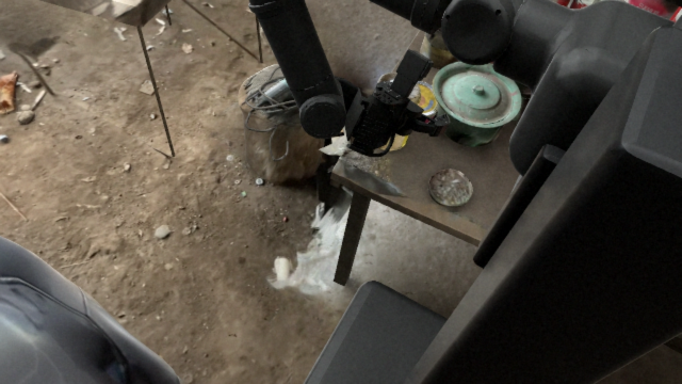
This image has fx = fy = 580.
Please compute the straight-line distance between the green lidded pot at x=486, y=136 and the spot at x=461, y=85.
~0.13 m
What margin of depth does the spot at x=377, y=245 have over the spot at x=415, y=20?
~1.27 m
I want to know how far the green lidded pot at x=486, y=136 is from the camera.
~1.36 m
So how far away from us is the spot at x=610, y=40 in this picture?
~0.60 m
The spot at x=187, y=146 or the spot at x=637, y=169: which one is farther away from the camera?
the spot at x=187, y=146
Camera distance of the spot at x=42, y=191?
~1.98 m
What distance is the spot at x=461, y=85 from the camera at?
~1.37 m
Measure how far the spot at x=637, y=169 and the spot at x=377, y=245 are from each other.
~1.61 m
